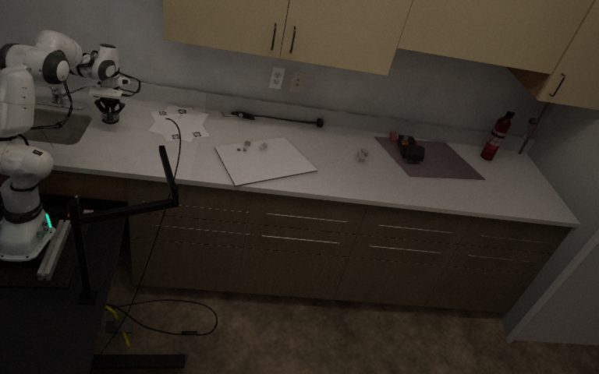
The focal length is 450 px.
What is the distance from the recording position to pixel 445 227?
7.413ft

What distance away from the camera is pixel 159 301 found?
2.458 meters

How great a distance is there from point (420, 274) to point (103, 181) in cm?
168.7

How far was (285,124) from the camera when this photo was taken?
8.127ft

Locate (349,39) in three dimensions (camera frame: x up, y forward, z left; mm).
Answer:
(623, 1887, -209)

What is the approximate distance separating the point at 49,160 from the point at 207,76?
103.7 cm

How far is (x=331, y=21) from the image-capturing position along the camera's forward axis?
1836 millimetres

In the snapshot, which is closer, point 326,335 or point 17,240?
point 17,240

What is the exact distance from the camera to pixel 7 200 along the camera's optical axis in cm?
153.3

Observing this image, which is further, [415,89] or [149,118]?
[415,89]

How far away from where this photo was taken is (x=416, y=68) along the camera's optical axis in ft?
7.760

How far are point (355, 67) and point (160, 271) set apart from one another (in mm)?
1422

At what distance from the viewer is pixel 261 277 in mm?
2416

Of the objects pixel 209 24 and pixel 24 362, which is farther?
pixel 209 24

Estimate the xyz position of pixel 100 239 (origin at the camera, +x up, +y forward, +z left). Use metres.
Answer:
(-0.211, 1.797, 0.799)

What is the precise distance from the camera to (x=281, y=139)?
92.06 inches

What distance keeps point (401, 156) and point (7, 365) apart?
1.936 meters
